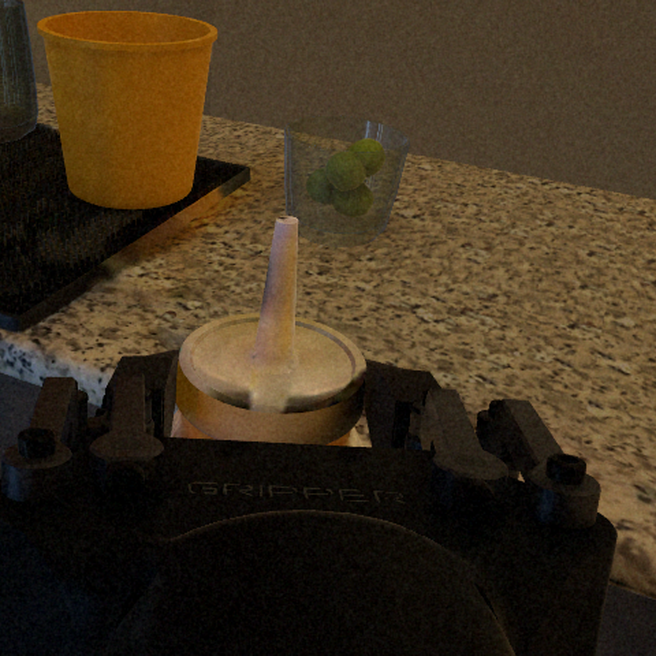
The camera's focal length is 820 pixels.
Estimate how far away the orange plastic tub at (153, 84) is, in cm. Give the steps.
Physical size ~ 10.0 cm
Edge pixels: (56, 110), (203, 110)
Apparent size = 203 - 56 = 147 px
Depth = focal length * physical size / apparent size = 820 * 10.0 / 147 = 55.8 cm
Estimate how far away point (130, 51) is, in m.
0.509
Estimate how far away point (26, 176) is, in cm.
63.8
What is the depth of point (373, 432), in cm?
20.3
